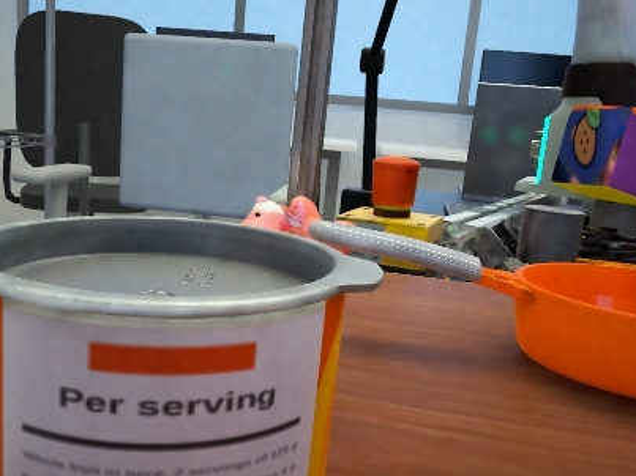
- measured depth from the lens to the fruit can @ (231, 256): 13.8 cm
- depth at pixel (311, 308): 9.1 cm
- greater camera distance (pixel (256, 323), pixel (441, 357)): pixel (441, 357)
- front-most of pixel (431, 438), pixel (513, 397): pixel (431, 438)
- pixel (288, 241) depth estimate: 13.0 cm
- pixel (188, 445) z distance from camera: 8.4 cm
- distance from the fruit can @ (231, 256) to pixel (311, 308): 5.0 cm
